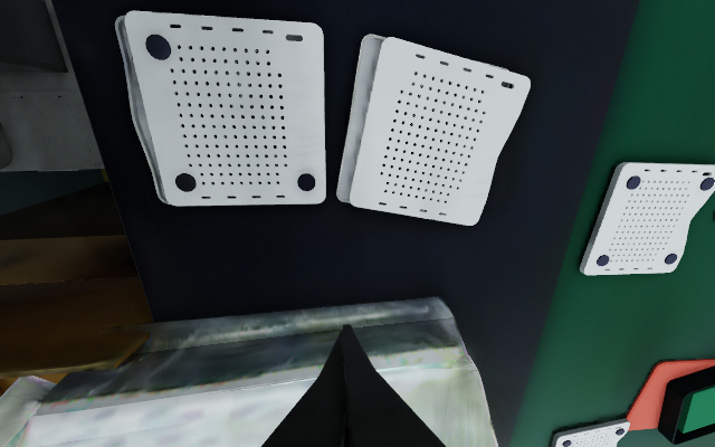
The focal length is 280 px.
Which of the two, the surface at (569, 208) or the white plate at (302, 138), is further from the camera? the surface at (569, 208)
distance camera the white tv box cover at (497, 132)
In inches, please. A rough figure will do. 8 in
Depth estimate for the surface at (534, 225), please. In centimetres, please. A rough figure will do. 24 cm
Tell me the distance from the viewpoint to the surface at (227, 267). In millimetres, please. 214 mm
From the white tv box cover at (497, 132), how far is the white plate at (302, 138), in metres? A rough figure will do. 0.13 m
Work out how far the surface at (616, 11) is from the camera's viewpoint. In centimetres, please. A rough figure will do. 18 cm
